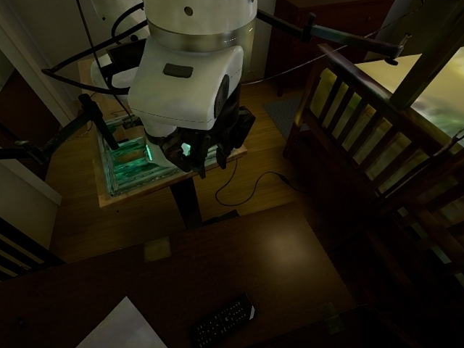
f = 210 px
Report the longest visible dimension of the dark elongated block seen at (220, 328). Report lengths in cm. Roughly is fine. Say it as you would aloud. Sixteen centimetres
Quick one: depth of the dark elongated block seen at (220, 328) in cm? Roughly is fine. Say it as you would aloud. Fifty centimetres
